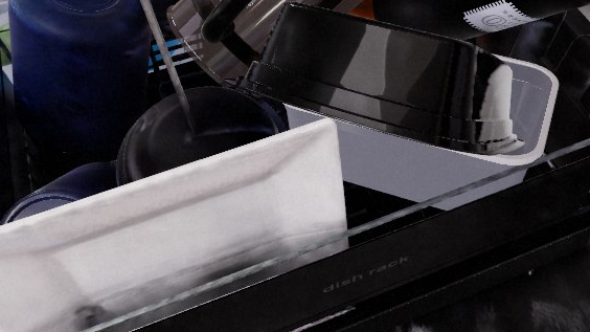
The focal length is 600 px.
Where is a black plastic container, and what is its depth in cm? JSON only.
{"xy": [333, 51], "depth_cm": 29.5}
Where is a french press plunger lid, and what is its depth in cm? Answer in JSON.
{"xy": [164, 140], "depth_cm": 34.7}
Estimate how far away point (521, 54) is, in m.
0.48
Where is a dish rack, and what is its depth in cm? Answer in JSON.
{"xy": [550, 216], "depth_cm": 42.5}
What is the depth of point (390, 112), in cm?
27.9
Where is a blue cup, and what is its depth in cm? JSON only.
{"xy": [68, 68], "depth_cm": 39.6}
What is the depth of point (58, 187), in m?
0.32
